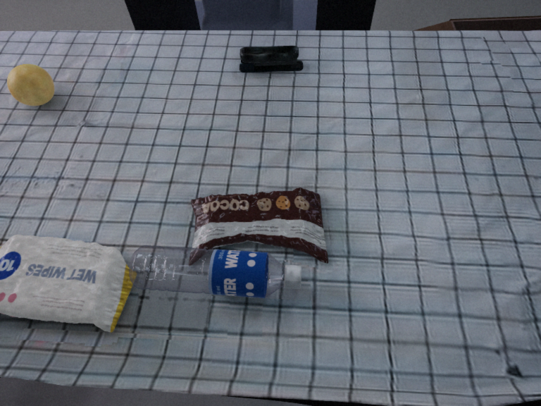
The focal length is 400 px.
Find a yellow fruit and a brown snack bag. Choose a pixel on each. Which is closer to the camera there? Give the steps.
Yellow fruit: at (25, 78), depth ≈ 69.1 cm
Brown snack bag: at (241, 224), depth ≈ 58.2 cm
Comparison: 58.2 < 69.1
Closer to the camera: brown snack bag
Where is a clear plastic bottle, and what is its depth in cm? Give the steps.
Pixel: (166, 270)
Edge pixels: (129, 266), (284, 276)
Apparent size = sqrt((284 - 129)^2 + (276 - 266)^2) = 155 px
True size ≈ 20.2 cm
Depth = focal length * true size / apparent size = 400 * 20.2 / 155 = 52.1 cm
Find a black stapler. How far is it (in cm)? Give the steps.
Pixel: (290, 63)
Edge pixels: (240, 59), (297, 58)
Apparent size = sqrt((297 - 240)^2 + (59 - 58)^2) = 57 px
True size ≈ 10.6 cm
Depth = focal length * true size / apparent size = 400 * 10.6 / 57 = 74.4 cm
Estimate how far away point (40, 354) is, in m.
0.51
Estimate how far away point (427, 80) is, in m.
0.75
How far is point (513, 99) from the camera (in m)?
0.71
